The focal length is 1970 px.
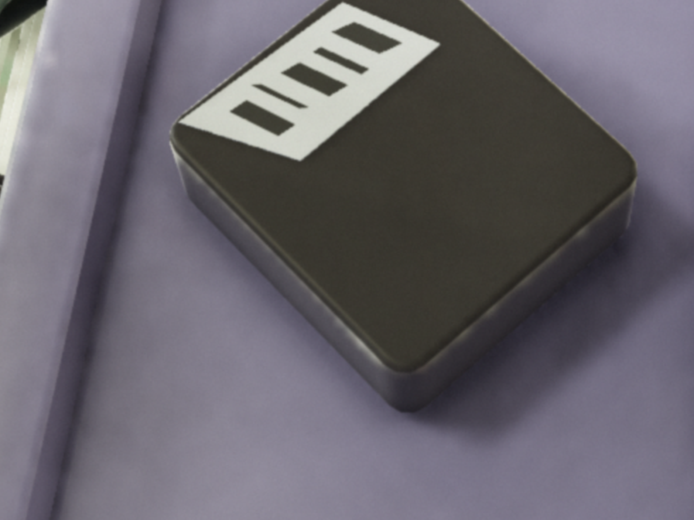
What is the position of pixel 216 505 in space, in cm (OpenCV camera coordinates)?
(-3.9, 7.3, 58.6)

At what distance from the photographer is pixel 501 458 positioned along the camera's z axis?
0.586m

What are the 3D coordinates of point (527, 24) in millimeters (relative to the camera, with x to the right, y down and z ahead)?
(60, -78, 647)

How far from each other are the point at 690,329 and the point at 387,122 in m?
0.112

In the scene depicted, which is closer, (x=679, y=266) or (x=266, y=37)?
(x=679, y=266)

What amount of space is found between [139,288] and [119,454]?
0.054m

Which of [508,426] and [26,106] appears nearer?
[508,426]

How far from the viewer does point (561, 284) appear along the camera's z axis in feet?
1.973

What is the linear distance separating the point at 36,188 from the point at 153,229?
39mm

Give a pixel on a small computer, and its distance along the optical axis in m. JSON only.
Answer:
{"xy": [423, 225], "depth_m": 0.576}

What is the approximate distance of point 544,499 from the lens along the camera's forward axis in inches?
22.85

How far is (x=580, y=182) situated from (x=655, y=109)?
6.6 cm

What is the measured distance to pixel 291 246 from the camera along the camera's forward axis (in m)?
0.576

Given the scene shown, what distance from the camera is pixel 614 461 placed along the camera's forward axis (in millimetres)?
584

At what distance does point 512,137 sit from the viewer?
0.586 metres

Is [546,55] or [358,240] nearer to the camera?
[358,240]

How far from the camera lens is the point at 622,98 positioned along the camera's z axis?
0.633 meters

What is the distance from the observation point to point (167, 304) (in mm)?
614
